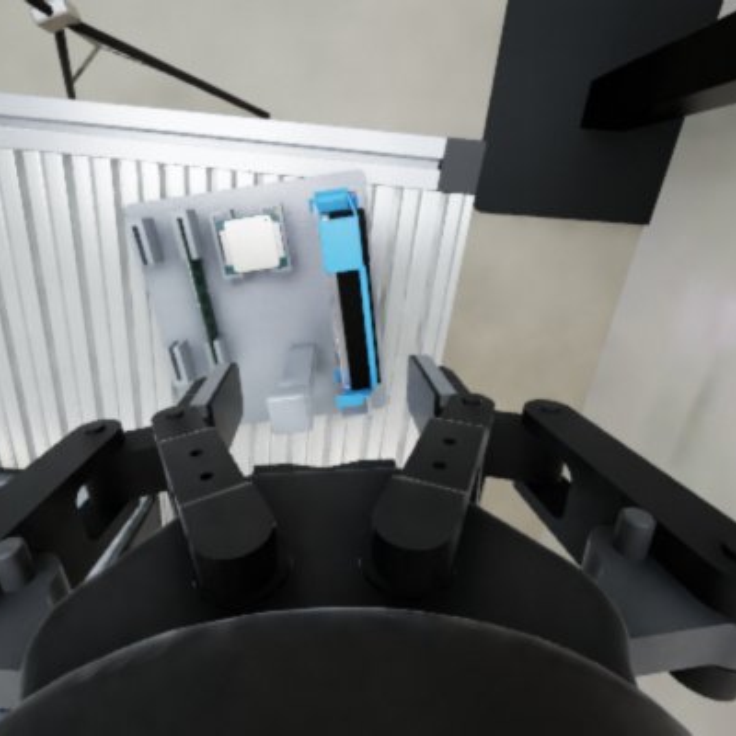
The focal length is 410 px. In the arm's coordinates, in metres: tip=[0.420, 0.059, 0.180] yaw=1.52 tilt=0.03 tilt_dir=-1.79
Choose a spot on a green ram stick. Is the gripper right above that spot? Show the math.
Green ram stick: at (203, 295)
Spot straight below the gripper: (330, 279)
Error right in the picture ≈ -0.112 m
Error up in the picture ≈ -0.007 m
Picture right, in the arm's axes = (cos(yaw), sin(yaw)) = (cos(1.52), sin(1.52)) = (0.051, 0.999)
Picture up, in the arm's axes = (-sin(yaw), cos(yaw)) = (-0.999, 0.051)
Move = error right * picture right + error up * picture up = -0.112 * (0.051, 0.999) + (-0.007) * (-0.999, 0.051) = (0.001, -0.112) m
Goal = tip + move = (0.420, 0.059) + (0.001, -0.112) = (0.421, -0.053) m
Distance to move = sqrt(0.001^2 + (-0.112)^2) = 0.112 m
Lined up (within 0.02 m)? 0.112 >= 0.02, so no
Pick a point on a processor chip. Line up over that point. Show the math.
Processor chip: at (254, 247)
Spot straight below the gripper: (330, 279)
Error right in the picture ≈ -0.063 m
Error up in the picture ≈ 0.032 m
Picture right, in the arm's axes = (cos(yaw), sin(yaw)) = (cos(1.52), sin(1.52)) = (0.051, 0.999)
Picture up, in the arm's axes = (-sin(yaw), cos(yaw)) = (-0.999, 0.051)
Move = error right * picture right + error up * picture up = -0.063 * (0.051, 0.999) + 0.032 * (-0.999, 0.051) = (-0.035, -0.061) m
Goal = tip + move = (0.420, 0.059) + (-0.035, -0.061) = (0.385, -0.002) m
Distance to move = sqrt((-0.035)^2 + (-0.061)^2) = 0.070 m
Already lined up (within 0.02 m)? 0.070 >= 0.02, so no
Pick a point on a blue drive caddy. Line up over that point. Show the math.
Blue drive caddy: at (348, 269)
Spot straight below the gripper: (330, 279)
Error right in the picture ≈ 0.012 m
Error up in the picture ≈ 0.031 m
Picture right, in the arm's axes = (cos(yaw), sin(yaw)) = (cos(1.52), sin(1.52)) = (0.051, 0.999)
Picture up, in the arm's axes = (-sin(yaw), cos(yaw)) = (-0.999, 0.051)
Move = error right * picture right + error up * picture up = 0.012 * (0.051, 0.999) + 0.031 * (-0.999, 0.051) = (-0.030, 0.014) m
Goal = tip + move = (0.420, 0.059) + (-0.030, 0.014) = (0.390, 0.073) m
Distance to move = sqrt((-0.030)^2 + 0.014^2) = 0.033 m
Already lined up (within 0.02 m)? 0.033 >= 0.02, so no
